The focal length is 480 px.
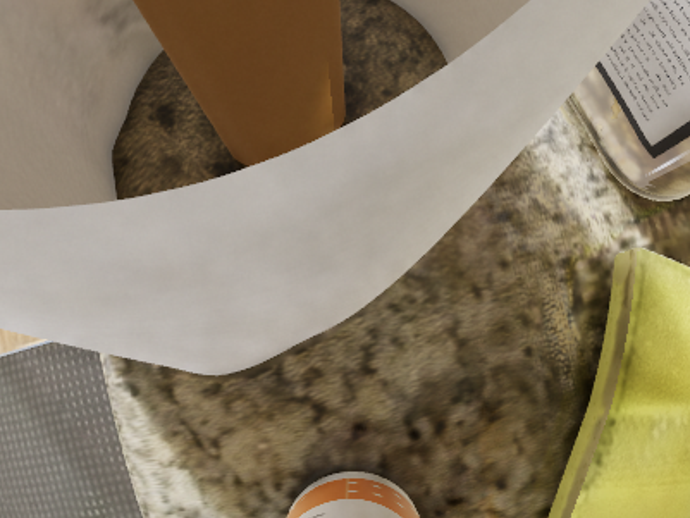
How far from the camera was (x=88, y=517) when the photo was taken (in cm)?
103.9

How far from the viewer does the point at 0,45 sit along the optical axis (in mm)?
101

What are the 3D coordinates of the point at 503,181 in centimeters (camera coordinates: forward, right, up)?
(17.8, 6.1, 3.1)

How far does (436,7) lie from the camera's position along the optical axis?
6.80 inches

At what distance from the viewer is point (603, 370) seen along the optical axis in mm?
157

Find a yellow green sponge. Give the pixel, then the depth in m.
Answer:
(608, 486), 0.139 m

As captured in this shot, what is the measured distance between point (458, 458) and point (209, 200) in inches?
6.61

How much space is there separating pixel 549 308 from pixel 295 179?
0.171m

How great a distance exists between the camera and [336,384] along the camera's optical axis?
167 millimetres

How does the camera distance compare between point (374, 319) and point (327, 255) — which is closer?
point (327, 255)

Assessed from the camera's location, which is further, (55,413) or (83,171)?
(55,413)

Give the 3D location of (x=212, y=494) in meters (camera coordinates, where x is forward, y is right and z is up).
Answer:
(0.161, -0.050, -0.087)

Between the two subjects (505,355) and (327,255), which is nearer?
(327,255)

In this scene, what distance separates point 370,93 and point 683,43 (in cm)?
11.7

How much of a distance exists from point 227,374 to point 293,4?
0.126 m

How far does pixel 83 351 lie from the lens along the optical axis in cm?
111.2

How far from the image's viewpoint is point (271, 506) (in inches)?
6.30

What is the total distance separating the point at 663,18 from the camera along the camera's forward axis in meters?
0.109
